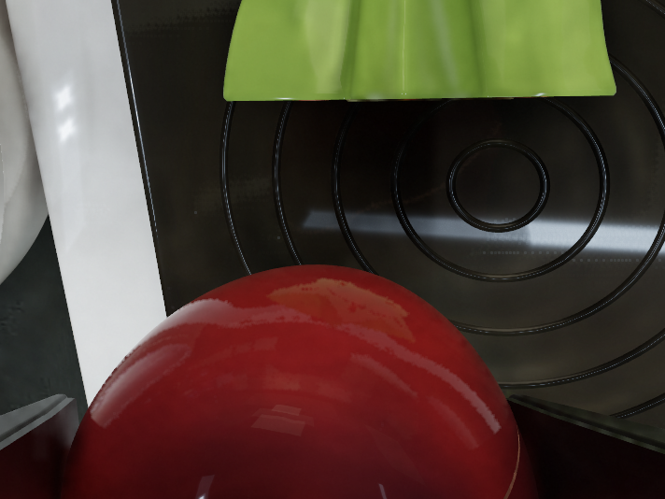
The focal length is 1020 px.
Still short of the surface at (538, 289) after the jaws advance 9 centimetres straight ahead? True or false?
false

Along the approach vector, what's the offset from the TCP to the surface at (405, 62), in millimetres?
about 13 millimetres

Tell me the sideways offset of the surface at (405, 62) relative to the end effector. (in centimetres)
1.3 centimetres to the right

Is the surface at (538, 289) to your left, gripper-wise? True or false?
false

